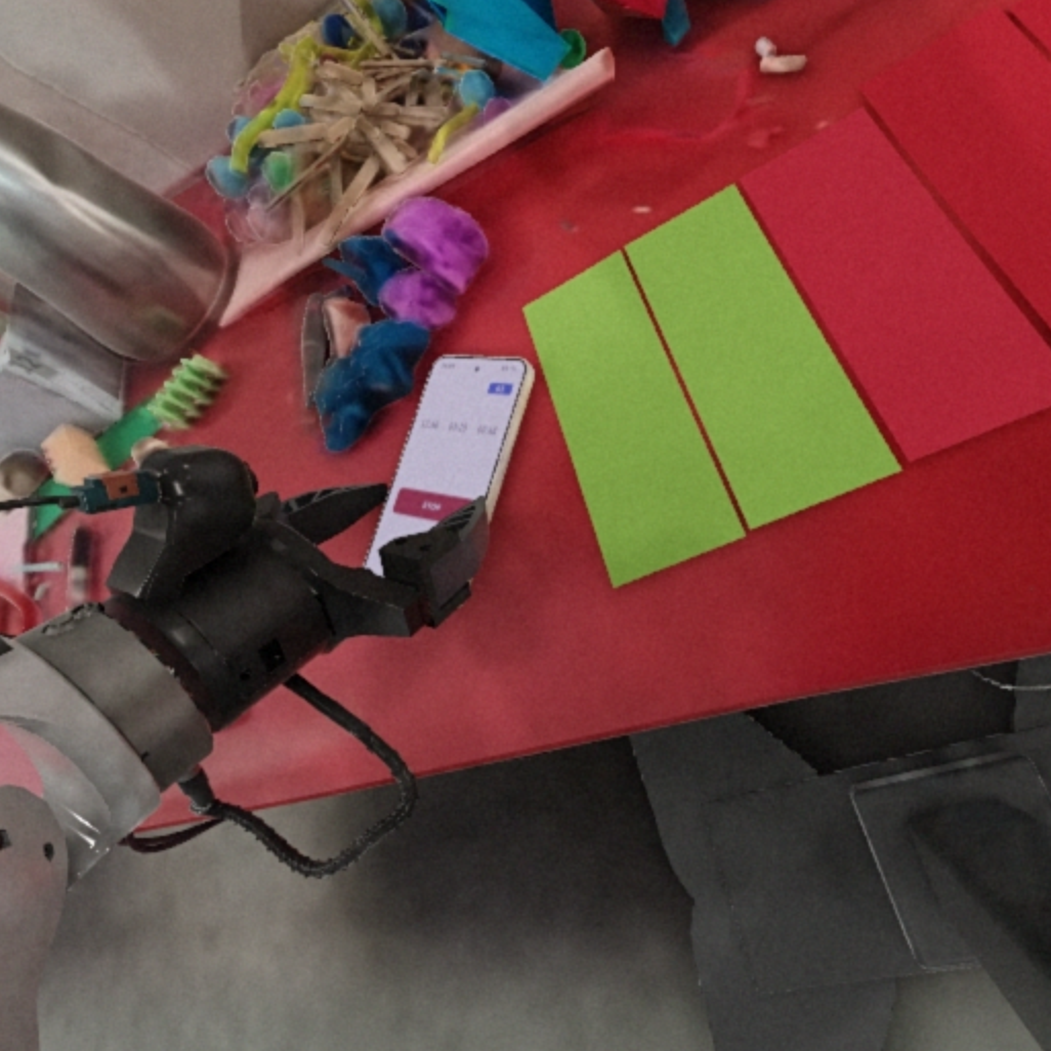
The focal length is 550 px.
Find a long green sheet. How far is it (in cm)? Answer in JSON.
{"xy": [638, 505], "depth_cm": 30.5}
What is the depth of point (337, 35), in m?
0.43
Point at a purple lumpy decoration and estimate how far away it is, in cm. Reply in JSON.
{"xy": [408, 232], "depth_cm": 38.0}
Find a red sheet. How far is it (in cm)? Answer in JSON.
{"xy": [1047, 150], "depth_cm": 27.4}
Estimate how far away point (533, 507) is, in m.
0.33
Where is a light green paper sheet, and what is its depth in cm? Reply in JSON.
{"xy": [752, 382], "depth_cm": 30.0}
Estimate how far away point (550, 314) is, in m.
0.36
